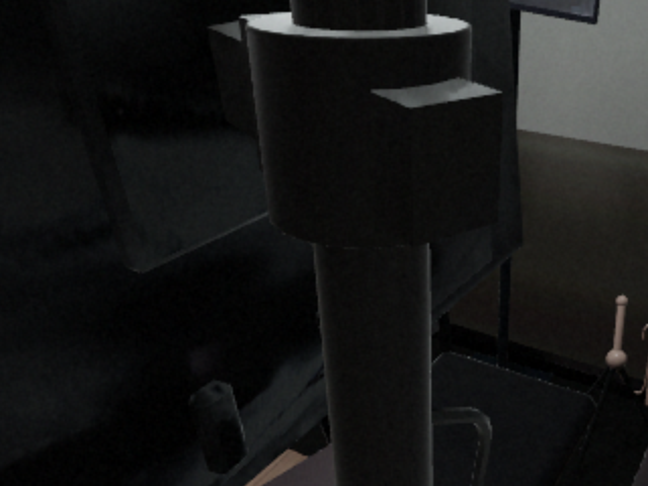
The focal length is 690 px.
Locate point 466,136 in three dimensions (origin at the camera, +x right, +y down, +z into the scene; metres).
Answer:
(0.032, -0.023, 0.151)

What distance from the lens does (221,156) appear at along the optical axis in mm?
252

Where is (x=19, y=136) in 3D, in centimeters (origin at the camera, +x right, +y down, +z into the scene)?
(-8.3, -2.9, 22.3)

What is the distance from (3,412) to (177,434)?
0.065 metres

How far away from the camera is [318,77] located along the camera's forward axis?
0.519 ft

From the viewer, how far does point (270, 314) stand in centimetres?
30.5

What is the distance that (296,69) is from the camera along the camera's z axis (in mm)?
161

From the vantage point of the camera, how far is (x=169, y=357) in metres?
0.268

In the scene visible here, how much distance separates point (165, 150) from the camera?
0.771 ft

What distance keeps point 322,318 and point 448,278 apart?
9.50 inches

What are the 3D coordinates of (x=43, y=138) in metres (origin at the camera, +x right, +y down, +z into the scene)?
(-0.078, -0.030, 0.228)

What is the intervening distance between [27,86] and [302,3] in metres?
0.097

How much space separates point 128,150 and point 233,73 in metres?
0.039

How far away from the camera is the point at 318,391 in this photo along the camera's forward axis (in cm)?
35.3

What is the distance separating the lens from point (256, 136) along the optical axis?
0.731ft

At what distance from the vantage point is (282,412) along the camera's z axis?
33.1cm
